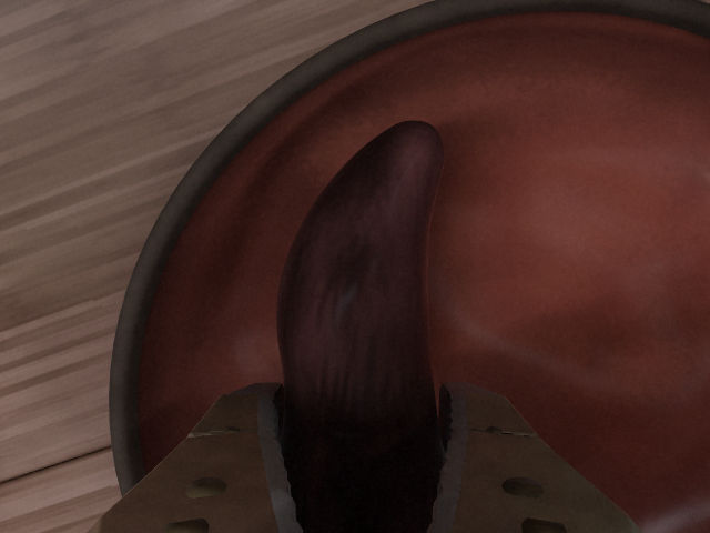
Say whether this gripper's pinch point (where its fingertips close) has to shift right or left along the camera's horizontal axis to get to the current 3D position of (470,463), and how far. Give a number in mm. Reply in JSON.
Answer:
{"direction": "right", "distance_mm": 19}

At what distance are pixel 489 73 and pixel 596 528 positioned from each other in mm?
116

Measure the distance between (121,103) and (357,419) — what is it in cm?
11.4

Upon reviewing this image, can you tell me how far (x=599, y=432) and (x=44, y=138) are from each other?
18.3 centimetres

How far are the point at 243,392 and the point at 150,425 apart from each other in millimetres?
32

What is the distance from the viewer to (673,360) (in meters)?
0.237

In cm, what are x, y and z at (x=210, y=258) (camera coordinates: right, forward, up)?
(-3.7, 20.8, 0.2)

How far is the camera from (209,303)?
216 mm

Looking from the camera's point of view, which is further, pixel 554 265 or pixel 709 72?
pixel 554 265

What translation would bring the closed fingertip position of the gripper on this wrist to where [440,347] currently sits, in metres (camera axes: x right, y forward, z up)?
(0.023, 0.026, 0.014)

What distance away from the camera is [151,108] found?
0.226 meters

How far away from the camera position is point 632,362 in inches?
9.36

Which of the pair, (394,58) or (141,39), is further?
(141,39)

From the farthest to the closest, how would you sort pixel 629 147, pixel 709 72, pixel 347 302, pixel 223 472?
pixel 629 147 > pixel 709 72 > pixel 347 302 > pixel 223 472

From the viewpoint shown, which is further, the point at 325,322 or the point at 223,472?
the point at 325,322

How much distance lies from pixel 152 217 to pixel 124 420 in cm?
6.6

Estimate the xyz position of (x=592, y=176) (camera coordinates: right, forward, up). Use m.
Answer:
(0.064, 0.220, 0.024)

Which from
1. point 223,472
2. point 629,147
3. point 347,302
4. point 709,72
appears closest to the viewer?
point 223,472

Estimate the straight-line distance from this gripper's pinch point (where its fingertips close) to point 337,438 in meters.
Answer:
0.038

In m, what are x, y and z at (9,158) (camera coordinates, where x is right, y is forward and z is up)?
(-0.098, 0.230, 0.031)

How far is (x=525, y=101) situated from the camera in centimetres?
20.8

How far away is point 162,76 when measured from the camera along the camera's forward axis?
223 mm

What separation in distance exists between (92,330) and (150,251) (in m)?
0.077

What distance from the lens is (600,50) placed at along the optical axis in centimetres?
19.2

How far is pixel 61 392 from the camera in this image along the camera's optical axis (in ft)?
0.828

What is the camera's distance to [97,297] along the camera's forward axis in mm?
243

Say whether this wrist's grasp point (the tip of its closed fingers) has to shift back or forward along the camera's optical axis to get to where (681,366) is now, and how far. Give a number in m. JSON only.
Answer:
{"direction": "forward", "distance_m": 0.027}
